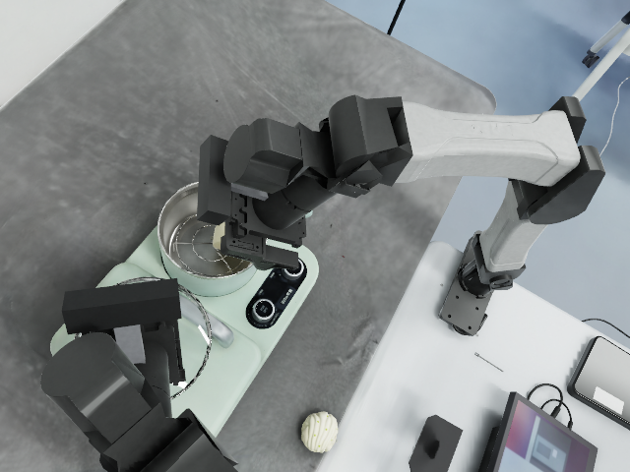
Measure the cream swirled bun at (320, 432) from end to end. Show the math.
Actual size ≈ 5.3 cm
Endpoints: (302, 432), (337, 432)
Size in the image = 337 - 302 = 35 px
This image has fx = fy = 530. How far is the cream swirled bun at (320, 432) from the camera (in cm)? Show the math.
Distance = focal length · actual size / size in the image = 530 · 5.3 / 35 = 80.3 cm
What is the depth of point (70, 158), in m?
0.914
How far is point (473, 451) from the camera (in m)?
0.839
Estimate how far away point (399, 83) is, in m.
1.144
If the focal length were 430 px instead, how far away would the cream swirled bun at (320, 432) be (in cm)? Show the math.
Distance = focal length · actual size / size in the image = 430 · 5.3 / 35 = 65.1 cm
